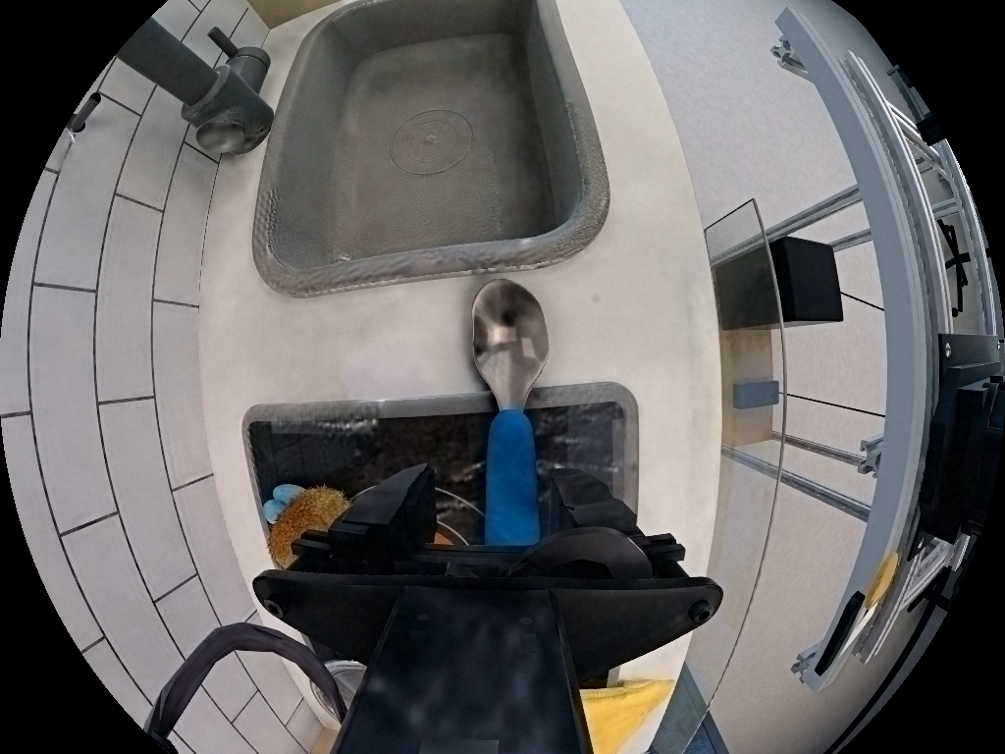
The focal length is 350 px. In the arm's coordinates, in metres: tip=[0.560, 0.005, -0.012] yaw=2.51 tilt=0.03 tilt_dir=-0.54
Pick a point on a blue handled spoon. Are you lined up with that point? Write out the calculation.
Blue handled spoon: at (516, 347)
Going straight down, the gripper lands at: (492, 495)
Error right in the image ≈ 0.009 m
Error up in the image ≈ 0.056 m
Image right, in the arm's axes = (cos(yaw), sin(yaw)) = (cos(2.51), sin(2.51)) = (-0.807, 0.590)
Image up, in the arm's axes = (-sin(yaw), cos(yaw)) = (-0.590, -0.807)
Move = error right × image right + error up × image up = 0.009 × (-0.807, 0.590) + 0.056 × (-0.590, -0.807) = (-0.040, -0.040) m
Goal = tip + move = (0.560, 0.005) + (-0.040, -0.040) = (0.520, -0.035) m
Distance to move = √((-0.040)² + (-0.040)²) = 0.057 m
Lined up (within 0.02 m)? 0.057 ≥ 0.02, so no
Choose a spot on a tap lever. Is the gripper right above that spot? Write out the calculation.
Tap lever: at (267, 62)
Going straight down, the gripper lands at: (492, 495)
Error right in the image ≈ -0.143 m
Error up in the image ≈ 0.240 m
Image right, in the arm's axes = (cos(yaw), sin(yaw)) = (cos(2.51), sin(2.51)) = (-0.807, 0.590)
Image up, in the arm's axes = (-sin(yaw), cos(yaw)) = (-0.590, -0.807)
Move = error right × image right + error up × image up = -0.143 × (-0.807, 0.590) + 0.240 × (-0.590, -0.807) = (-0.026, -0.278) m
Goal = tip + move = (0.560, 0.005) + (-0.026, -0.278) = (0.534, -0.273) m
Distance to move = √((-0.026)² + (-0.278)²) = 0.279 m
Lined up (within 0.02 m)? 0.279 ≥ 0.02, so no
